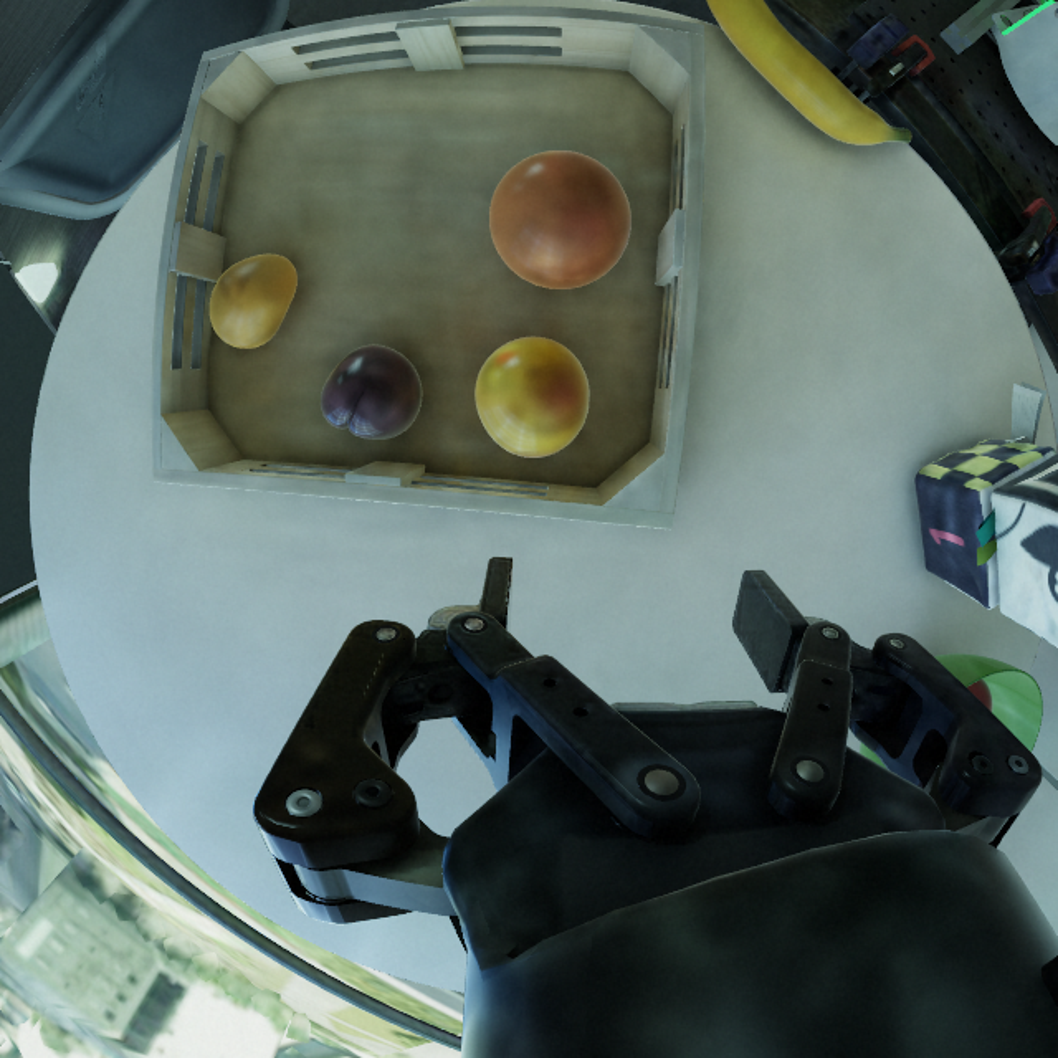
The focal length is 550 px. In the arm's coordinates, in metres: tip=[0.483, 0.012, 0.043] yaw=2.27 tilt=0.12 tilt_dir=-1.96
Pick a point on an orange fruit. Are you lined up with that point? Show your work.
Orange fruit: pixel (584, 235)
Going straight down, the gripper lands at: (605, 515)
Offset right in the image ≈ -0.018 m
Offset up in the image ≈ 0.129 m
Image right, in the arm's axes = (cos(yaw), sin(yaw)) = (cos(2.27), sin(2.27)) = (-0.644, 0.765)
Image up, in the arm's axes = (-sin(yaw), cos(yaw)) = (-0.765, -0.644)
Move = offset right × image right + offset up × image up = -0.018 × (-0.644, 0.765) + 0.129 × (-0.765, -0.644) = (-0.087, -0.097) m
Goal = tip + move = (0.483, 0.012) + (-0.087, -0.097) = (0.396, -0.085) m
Length of the move = √((-0.087)² + (-0.097)²) = 0.130 m
Lined up (within 0.02 m)? 0.130 ≥ 0.02, so no
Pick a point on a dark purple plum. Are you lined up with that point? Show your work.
Dark purple plum: pixel (359, 384)
Going straight down, the gripper lands at: (605, 515)
Offset right in the image ≈ -0.122 m
Offset up in the image ≈ 0.060 m
Image right, in the arm's axes = (cos(yaw), sin(yaw)) = (cos(2.27), sin(2.27)) = (-0.644, 0.765)
Image up, in the arm's axes = (-sin(yaw), cos(yaw)) = (-0.765, -0.644)
Move = offset right × image right + offset up × image up = -0.122 × (-0.644, 0.765) + 0.060 × (-0.765, -0.644) = (0.033, -0.132) m
Goal = tip + move = (0.483, 0.012) + (0.033, -0.132) = (0.516, -0.120) m
Length of the move = √(0.033² + (-0.132)²) = 0.136 m
Lined up (within 0.02 m)? 0.136 ≥ 0.02, so no
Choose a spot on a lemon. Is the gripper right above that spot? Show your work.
Lemon: pixel (243, 296)
Going straight down, the gripper lands at: (605, 515)
Offset right in the image ≈ -0.197 m
Offset up in the image ≈ 0.111 m
Image right, in the arm's axes = (cos(yaw), sin(yaw)) = (cos(2.27), sin(2.27)) = (-0.644, 0.765)
Image up, in the arm's axes = (-sin(yaw), cos(yaw)) = (-0.765, -0.644)
Move = offset right × image right + offset up × image up = -0.197 × (-0.644, 0.765) + 0.111 × (-0.765, -0.644) = (0.042, -0.222) m
Goal = tip + move = (0.483, 0.012) + (0.042, -0.222) = (0.525, -0.210) m
Length of the move = √(0.042² + (-0.222)²) = 0.226 m
Lined up (within 0.02 m)? 0.226 ≥ 0.02, so no
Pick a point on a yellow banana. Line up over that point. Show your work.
Yellow banana: pixel (777, 48)
Going straight down, the gripper lands at: (605, 515)
Offset right in the image ≈ 0.093 m
Offset up in the image ≈ 0.283 m
Image right, in the arm's axes = (cos(yaw), sin(yaw)) = (cos(2.27), sin(2.27)) = (-0.644, 0.765)
Image up, in the arm's axes = (-sin(yaw), cos(yaw)) = (-0.765, -0.644)
Move = offset right × image right + offset up × image up = 0.093 × (-0.644, 0.765) + 0.283 × (-0.765, -0.644) = (-0.276, -0.111) m
Goal = tip + move = (0.483, 0.012) + (-0.276, -0.111) = (0.207, -0.099) m
Length of the move = √((-0.276)² + (-0.111)²) = 0.297 m
Lined up before the move (within 0.02 m)? 0.297 ≥ 0.02, so no
